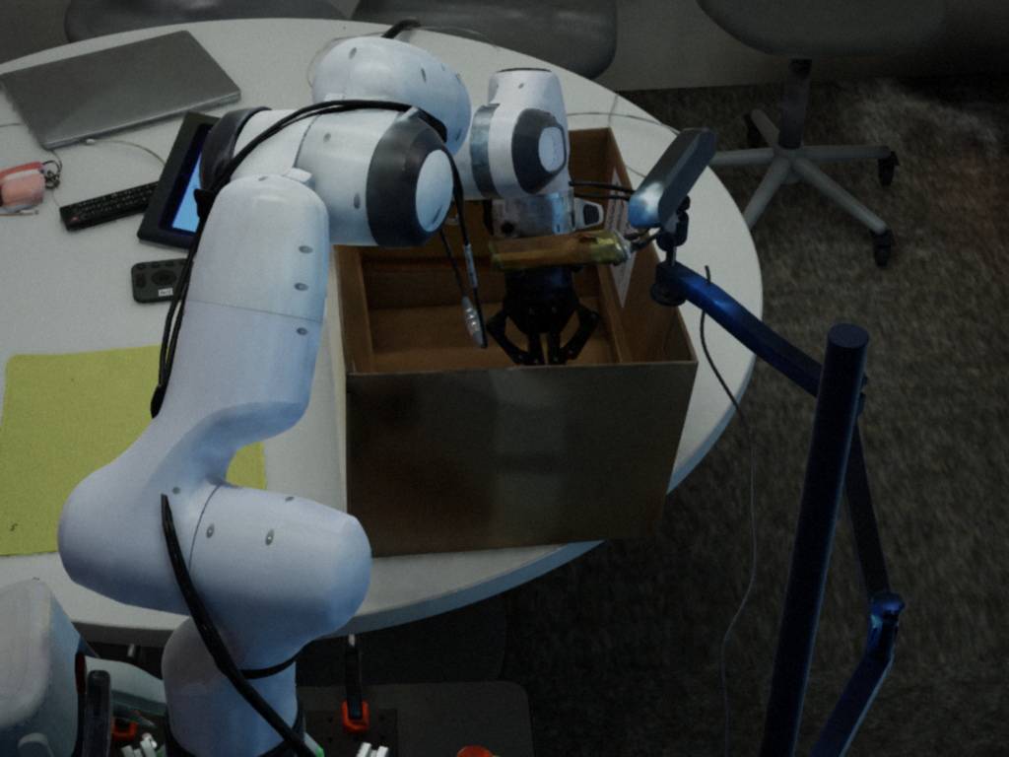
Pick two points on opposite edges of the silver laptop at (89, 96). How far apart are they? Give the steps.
Real span ≈ 31.6 cm
Opposite edges: (19, 113), (219, 65)
Span in pixels = √((219 − 19)² + (113 − 65)²) = 206 px
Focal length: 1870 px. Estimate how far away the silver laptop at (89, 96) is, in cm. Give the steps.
Distance from the camera = focal length × real span / span in pixels = 1870 × 31.6 / 206 = 286.9 cm
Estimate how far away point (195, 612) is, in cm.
144.6
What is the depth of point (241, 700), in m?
1.528
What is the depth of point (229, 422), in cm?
144.8
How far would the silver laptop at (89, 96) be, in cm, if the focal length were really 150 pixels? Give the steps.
Distance from the camera = focal length × real span / span in pixels = 150 × 31.6 / 206 = 23.0 cm
